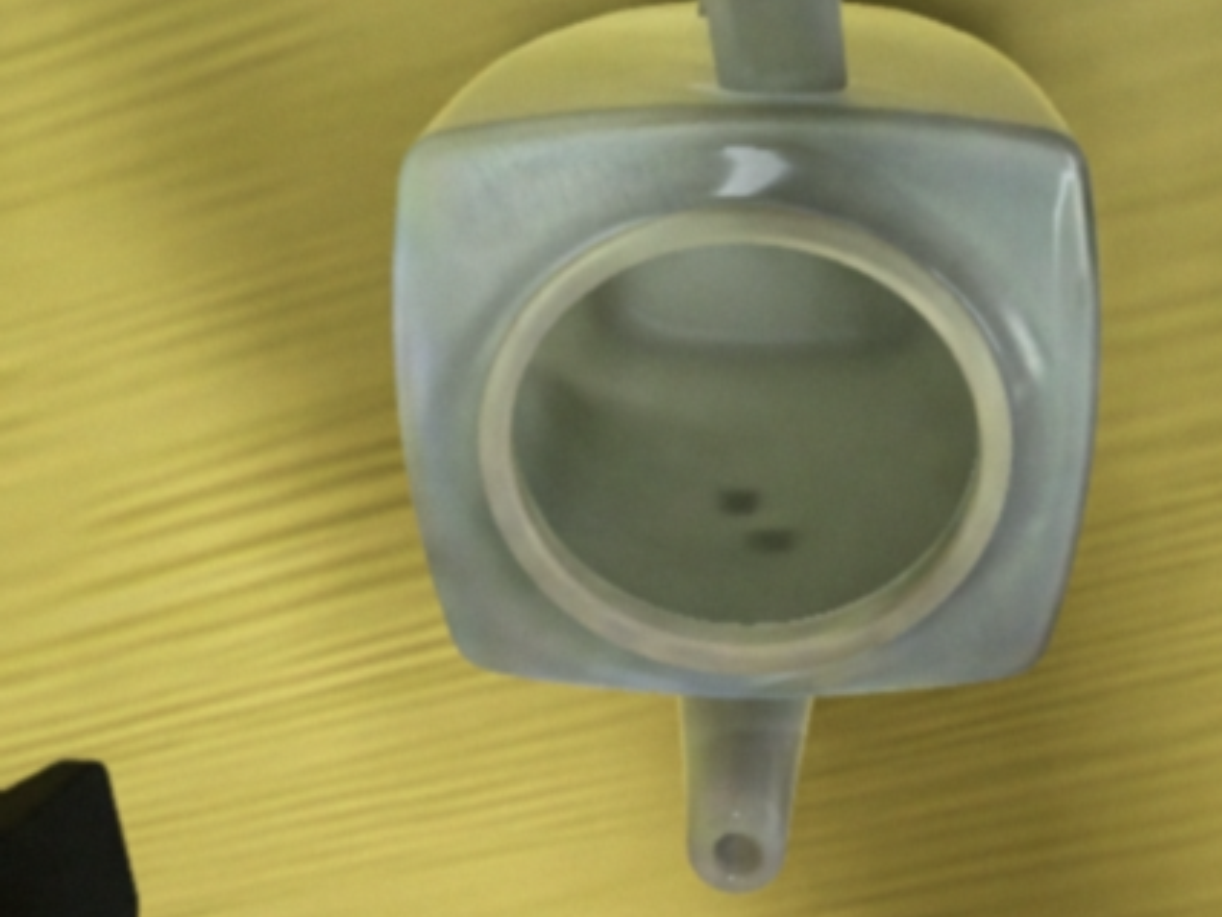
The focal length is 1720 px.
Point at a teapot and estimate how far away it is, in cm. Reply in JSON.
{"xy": [690, 237], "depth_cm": 14.4}
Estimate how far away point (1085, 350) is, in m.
0.153
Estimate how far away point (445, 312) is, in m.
0.151
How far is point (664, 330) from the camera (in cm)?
22.0
